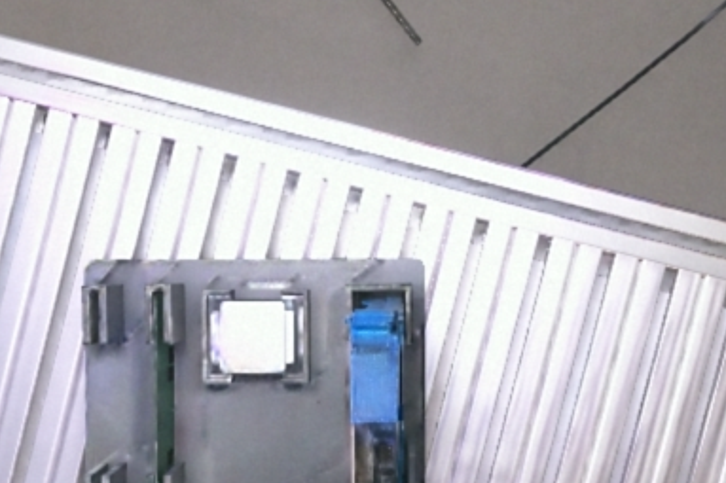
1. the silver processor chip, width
Approx. 0.052 metres.
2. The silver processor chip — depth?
Approx. 0.354 metres.
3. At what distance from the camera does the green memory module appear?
Approx. 0.356 metres.
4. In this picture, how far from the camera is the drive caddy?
Approx. 0.222 metres.
